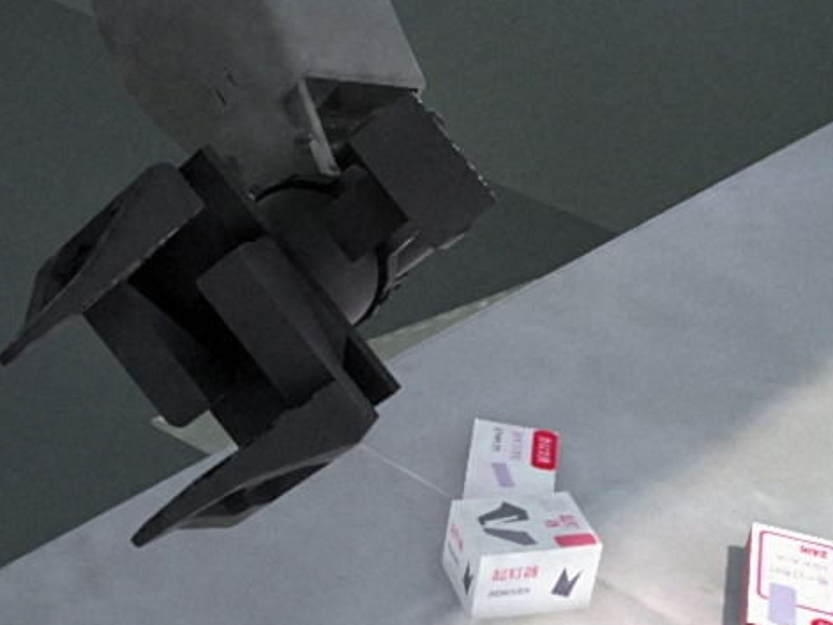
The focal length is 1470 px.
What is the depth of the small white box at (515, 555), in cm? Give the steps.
True size ≈ 6.6 cm
Edges: (441, 561), (601, 549)
Apparent size = √((601 - 441)² + (561 - 549)²) = 160 px
Depth = focal length · true size / apparent size = 1470 · 6.6 / 160 = 60.6 cm
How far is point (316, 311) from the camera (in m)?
0.476
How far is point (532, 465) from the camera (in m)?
0.644
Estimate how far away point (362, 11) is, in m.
0.615
